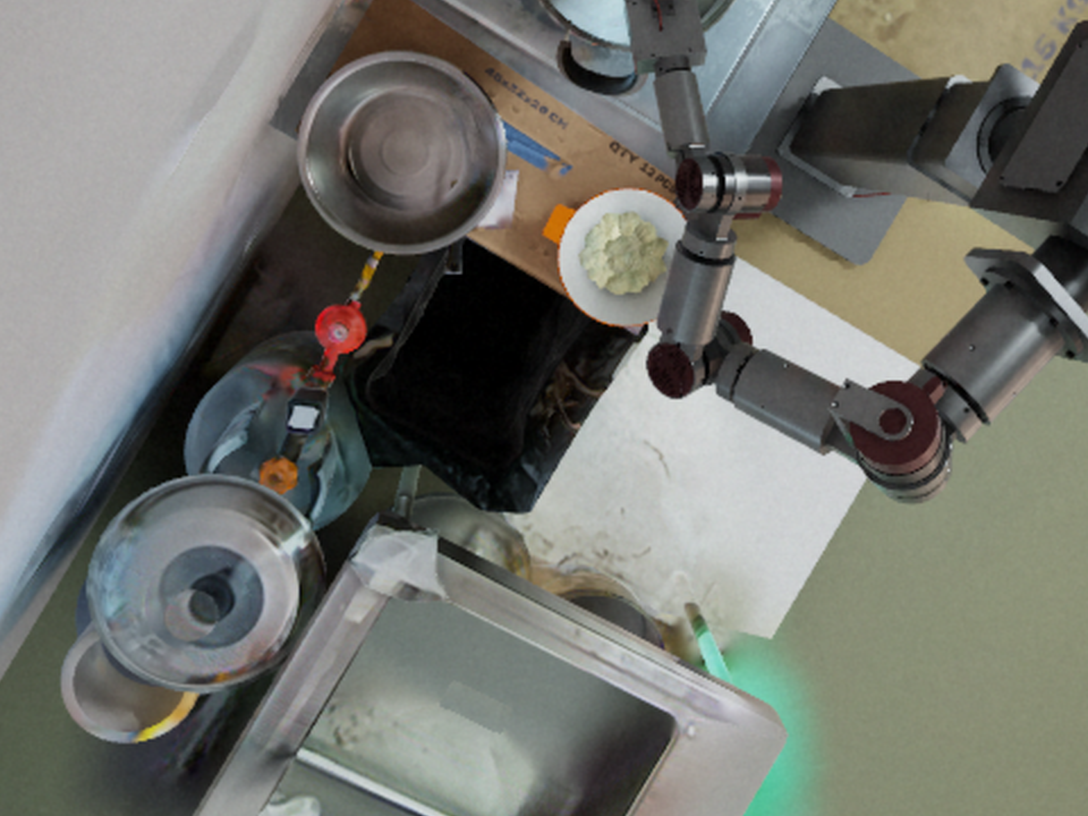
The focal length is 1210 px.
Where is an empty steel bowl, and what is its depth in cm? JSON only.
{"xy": [440, 130], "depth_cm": 172.7}
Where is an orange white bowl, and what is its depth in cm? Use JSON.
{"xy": [570, 245], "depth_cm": 175.1}
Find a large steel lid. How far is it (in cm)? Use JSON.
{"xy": [257, 533], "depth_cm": 178.6}
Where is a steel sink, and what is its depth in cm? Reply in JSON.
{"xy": [563, 721], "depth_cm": 208.2}
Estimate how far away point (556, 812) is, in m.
2.095
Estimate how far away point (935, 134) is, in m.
1.812
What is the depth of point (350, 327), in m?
1.915
